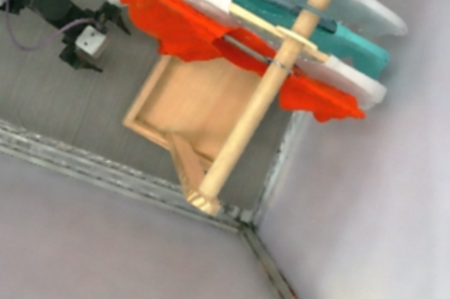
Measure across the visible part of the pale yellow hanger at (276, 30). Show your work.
Actual size ≈ 16.8 cm
Endpoints: (230, 5), (328, 59)
Apparent size = √((328 - 230)² + (59 - 5)²) = 112 px
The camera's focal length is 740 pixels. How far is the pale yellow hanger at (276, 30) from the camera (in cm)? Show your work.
Distance from the camera = focal length × actual size / apparent size = 740 × 16.8 / 112 = 111.0 cm
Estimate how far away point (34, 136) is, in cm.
152.5
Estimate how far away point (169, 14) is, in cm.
130.4
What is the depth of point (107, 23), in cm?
150.9
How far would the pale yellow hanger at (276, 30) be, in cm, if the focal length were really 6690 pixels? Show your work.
Distance from the camera = focal length × actual size / apparent size = 6690 × 16.8 / 112 = 1003.5 cm
